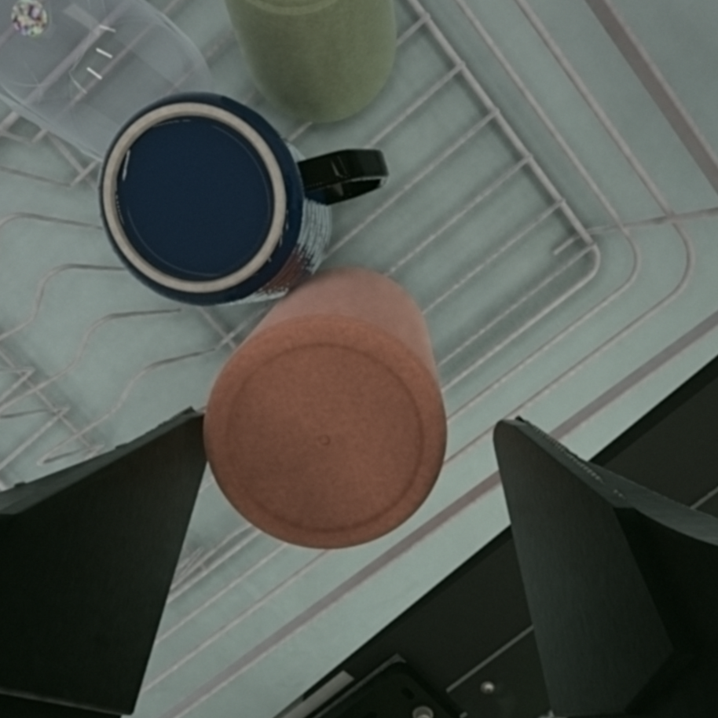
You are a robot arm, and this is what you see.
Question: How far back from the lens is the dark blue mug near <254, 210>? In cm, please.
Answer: 18.3

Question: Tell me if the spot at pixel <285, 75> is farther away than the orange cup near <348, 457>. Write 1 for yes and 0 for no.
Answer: 1

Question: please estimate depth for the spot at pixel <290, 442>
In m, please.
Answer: 0.128

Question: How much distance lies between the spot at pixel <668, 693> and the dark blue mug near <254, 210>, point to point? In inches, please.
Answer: 6.9

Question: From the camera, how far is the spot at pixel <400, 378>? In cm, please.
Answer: 12.3

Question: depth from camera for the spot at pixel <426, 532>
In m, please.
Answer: 0.198

